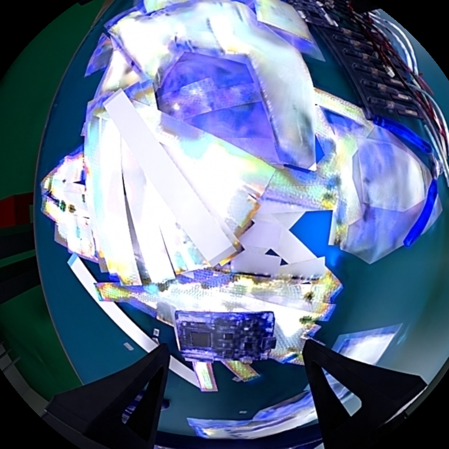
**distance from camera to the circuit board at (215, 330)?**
9.9 cm.

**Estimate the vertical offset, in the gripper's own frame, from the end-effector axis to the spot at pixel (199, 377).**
Down by 4.5 cm.

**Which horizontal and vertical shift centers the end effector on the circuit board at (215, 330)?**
Left by 1.4 cm, then up by 1.1 cm.

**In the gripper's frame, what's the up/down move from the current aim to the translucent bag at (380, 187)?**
Up by 10.1 cm.

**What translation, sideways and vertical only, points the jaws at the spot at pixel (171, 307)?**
Left by 4.0 cm, then up by 2.5 cm.

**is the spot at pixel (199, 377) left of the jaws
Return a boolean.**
True

